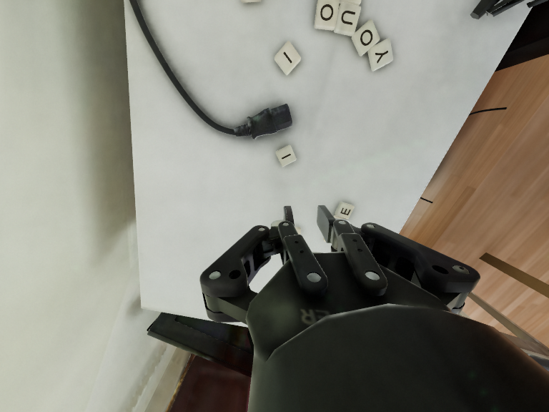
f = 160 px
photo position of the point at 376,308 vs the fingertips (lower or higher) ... Lower
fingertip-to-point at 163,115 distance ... 187 millimetres
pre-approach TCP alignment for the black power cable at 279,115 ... 25 millimetres to the left / 97 millimetres up
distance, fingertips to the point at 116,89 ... 313 millimetres
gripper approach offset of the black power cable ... 26 millimetres
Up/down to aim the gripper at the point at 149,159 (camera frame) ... Up
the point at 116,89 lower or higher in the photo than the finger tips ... Higher
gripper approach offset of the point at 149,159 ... 47 millimetres
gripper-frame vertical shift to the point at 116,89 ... 142 millimetres up
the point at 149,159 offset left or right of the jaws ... 180 millimetres to the left
